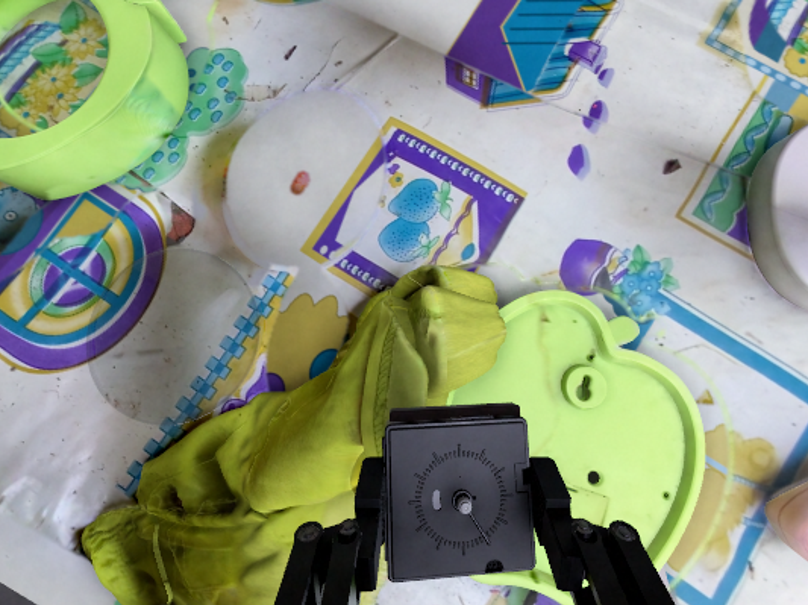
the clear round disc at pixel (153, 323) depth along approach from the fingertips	14.9 centimetres
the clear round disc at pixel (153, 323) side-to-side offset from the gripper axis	left by 20.1 centimetres
